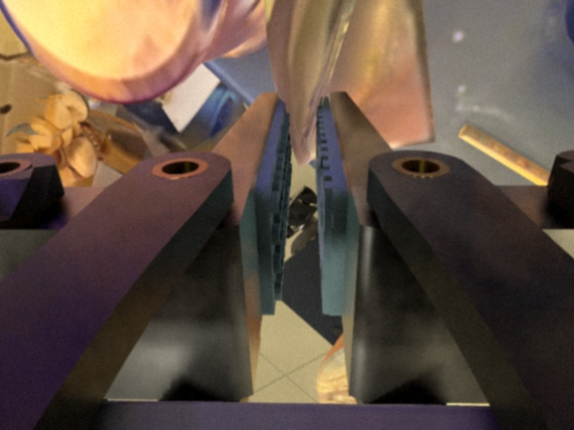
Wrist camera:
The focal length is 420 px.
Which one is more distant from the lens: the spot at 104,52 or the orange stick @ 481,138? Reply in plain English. Looking at the spot at 104,52 and the orange stick @ 481,138, the one further back is the orange stick @ 481,138.
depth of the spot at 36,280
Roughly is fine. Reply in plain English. The spot at 36,280 is at a depth of 0.03 m.
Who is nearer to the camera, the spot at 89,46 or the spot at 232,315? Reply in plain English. Weighing the spot at 89,46 against the spot at 232,315 for camera distance, the nearer is the spot at 232,315.
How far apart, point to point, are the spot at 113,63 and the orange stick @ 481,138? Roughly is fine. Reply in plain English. The distance from the spot at 113,63 to the orange stick @ 481,138 is 0.18 m.
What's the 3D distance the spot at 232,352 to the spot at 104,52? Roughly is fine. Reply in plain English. Between the spot at 232,352 and the spot at 104,52, the distance is 0.15 m.
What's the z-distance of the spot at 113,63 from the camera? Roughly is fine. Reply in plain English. Relative to the camera, the spot at 113,63 sits at a depth of 0.16 m.
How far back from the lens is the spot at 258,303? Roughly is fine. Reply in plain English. Measured from the camera, the spot at 258,303 is 0.06 m away.
